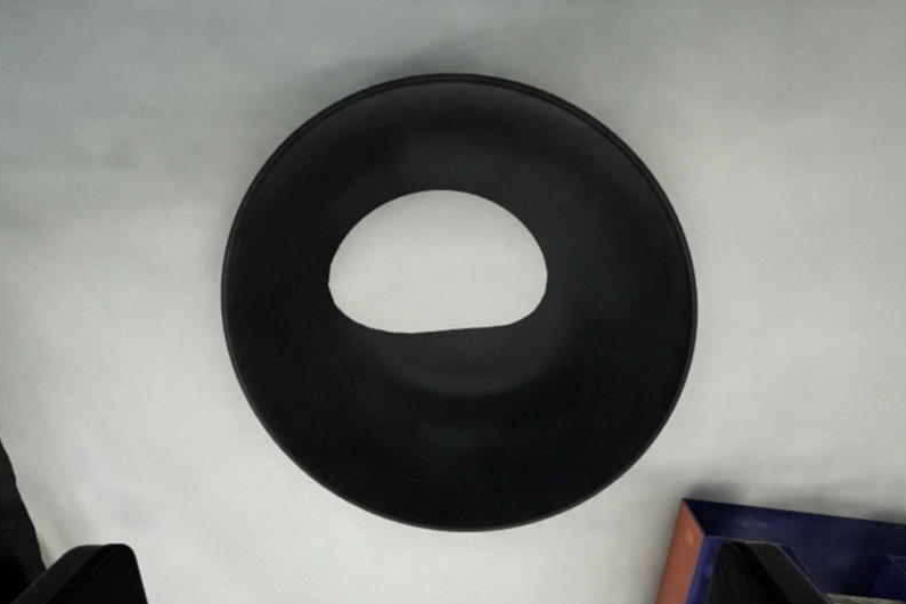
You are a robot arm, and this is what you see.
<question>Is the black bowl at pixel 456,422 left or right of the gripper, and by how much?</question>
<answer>0.3 centimetres to the right.</answer>
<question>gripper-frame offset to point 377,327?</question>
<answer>3.4 centimetres to the left, 1.7 centimetres down and 18.6 centimetres forward.</answer>
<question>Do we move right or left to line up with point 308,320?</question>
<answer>Left.</answer>
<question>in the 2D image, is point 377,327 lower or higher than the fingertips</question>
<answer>Higher.</answer>
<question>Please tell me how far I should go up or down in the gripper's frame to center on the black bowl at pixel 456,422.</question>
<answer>6.2 centimetres down.</answer>
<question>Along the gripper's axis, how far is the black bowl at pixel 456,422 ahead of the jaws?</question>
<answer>17.6 centimetres.</answer>
